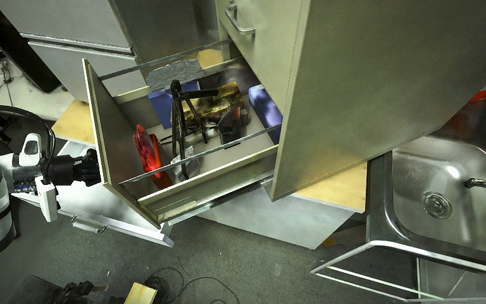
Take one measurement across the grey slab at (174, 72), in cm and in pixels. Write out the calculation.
Real size ≈ 15.4 cm
Opposite edges: (146, 81), (200, 65)
Apparent size = √((200 − 146)² + (81 − 65)²) = 56 px
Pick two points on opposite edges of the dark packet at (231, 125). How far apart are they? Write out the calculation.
Real size ≈ 6.8 cm
Opposite edges: (217, 126), (241, 125)
Apparent size = √((241 − 217)² + (126 − 125)²) = 24 px
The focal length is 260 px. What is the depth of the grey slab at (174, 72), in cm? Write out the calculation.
Distance from the camera = focal length × real size / apparent size = 260 × 15.4 / 56 = 71.5 cm
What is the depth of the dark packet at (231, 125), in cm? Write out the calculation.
Distance from the camera = focal length × real size / apparent size = 260 × 6.8 / 24 = 73.7 cm
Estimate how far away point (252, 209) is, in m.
1.211
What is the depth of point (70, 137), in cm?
101.5
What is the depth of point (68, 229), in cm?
172.7
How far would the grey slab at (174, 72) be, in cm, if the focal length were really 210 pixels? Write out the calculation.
Distance from the camera = focal length × real size / apparent size = 210 × 15.4 / 56 = 57.8 cm
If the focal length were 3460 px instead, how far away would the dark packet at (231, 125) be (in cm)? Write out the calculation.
Distance from the camera = focal length × real size / apparent size = 3460 × 6.8 / 24 = 980.3 cm
